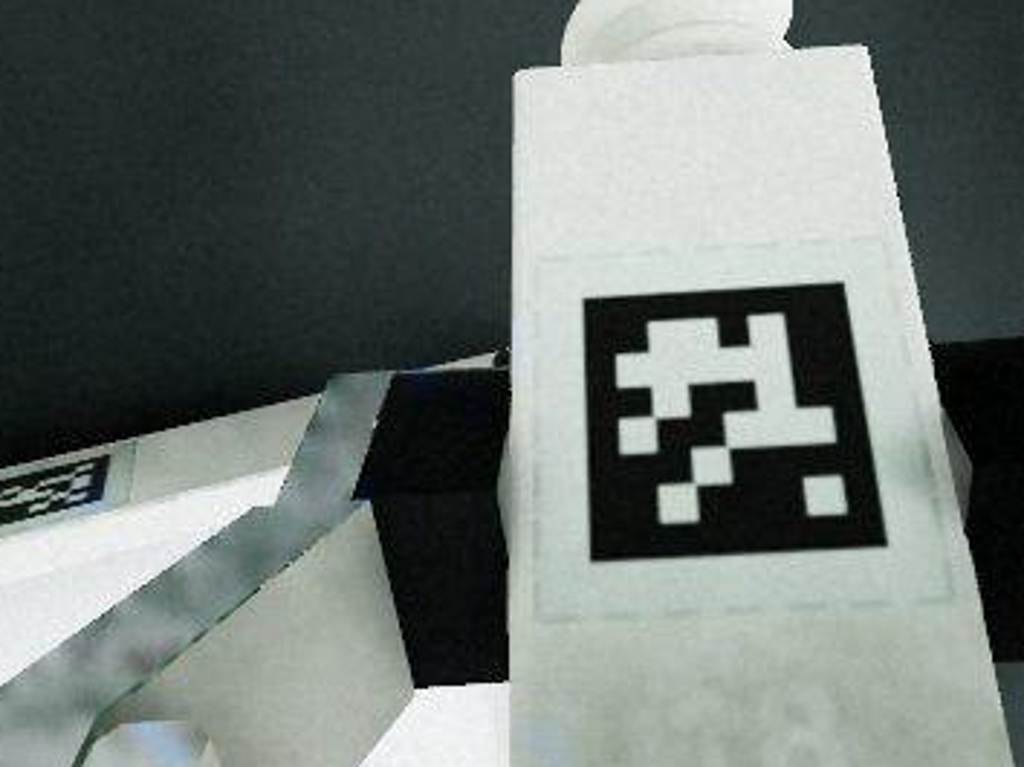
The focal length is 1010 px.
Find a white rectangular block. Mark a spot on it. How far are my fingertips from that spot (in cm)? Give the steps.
Where the fingertips would meet: pixel (712, 421), depth ≈ 8.3 cm
White rectangular block: pixel (704, 588), depth ≈ 6.4 cm
Ahead = object depth - fingertip depth = 6.4 - 8.3 = -1.9 cm
Right of the fingertips ≈ -0.2 cm
Down from the fingertips ≈ 0.8 cm
Straight-line distance = √(ahead² + right² + down²) = √((-1.9)² + (-0.2)² + 0.8²) = 2.1 cm
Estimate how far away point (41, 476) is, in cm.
15.4
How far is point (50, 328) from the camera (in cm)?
16.1
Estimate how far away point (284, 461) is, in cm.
14.9
